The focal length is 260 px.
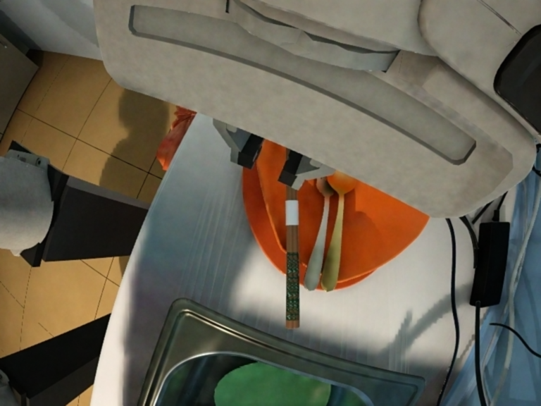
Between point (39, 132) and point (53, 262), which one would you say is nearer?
point (53, 262)

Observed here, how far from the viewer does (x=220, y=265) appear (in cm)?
32.4

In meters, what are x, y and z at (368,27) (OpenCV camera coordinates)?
(0.018, -0.032, 0.038)

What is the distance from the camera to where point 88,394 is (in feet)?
3.378

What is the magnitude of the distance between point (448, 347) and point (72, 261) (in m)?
1.631

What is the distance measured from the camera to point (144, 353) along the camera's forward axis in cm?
30.3

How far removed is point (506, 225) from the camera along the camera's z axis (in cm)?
30.7

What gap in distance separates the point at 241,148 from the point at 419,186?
97 millimetres

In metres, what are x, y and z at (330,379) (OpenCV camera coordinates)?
(0.083, 0.247, 0.302)

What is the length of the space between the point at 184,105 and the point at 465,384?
1.768 ft

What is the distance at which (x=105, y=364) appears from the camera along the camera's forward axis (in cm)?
29.6

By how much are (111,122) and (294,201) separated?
145.9 centimetres

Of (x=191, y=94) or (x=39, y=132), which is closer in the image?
(x=191, y=94)

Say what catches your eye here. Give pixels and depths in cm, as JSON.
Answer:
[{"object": "black power adapter", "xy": [496, 257], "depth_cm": 30.0}, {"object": "gold spoon", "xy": [339, 177], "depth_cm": 30.9}, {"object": "brown chopsticks", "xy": [291, 251], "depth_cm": 23.7}]

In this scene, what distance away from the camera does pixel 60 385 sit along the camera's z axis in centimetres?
39.5

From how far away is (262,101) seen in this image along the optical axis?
3.80 inches

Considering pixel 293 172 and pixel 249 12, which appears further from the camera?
pixel 293 172

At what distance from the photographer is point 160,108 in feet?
4.186
